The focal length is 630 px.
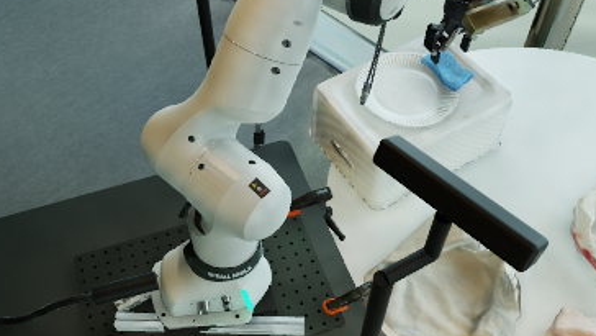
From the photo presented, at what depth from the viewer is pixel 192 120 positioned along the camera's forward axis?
83.3cm

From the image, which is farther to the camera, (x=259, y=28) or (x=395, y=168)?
(x=259, y=28)

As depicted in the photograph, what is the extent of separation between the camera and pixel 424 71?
1.465m

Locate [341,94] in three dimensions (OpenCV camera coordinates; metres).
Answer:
(0.097, -0.166, 1.432)

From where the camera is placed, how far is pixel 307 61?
9.172ft

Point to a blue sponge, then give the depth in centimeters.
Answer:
[444, 68], 142.9 centimeters

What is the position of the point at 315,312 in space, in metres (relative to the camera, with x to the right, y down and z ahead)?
(0.031, 0.264, 1.149)

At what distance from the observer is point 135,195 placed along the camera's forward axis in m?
1.320

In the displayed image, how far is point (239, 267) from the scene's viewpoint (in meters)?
1.021

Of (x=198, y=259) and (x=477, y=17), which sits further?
(x=477, y=17)

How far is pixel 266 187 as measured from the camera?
0.825 metres

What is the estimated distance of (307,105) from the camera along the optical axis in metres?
2.638

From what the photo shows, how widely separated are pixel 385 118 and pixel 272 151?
0.254 metres

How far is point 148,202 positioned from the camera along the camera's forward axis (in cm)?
131.0

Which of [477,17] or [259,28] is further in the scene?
[477,17]

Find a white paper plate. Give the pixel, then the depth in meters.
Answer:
(408, 90), 1.432 meters

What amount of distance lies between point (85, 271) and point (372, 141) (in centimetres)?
64.0

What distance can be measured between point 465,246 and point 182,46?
1.914 meters

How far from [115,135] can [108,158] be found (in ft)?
0.391
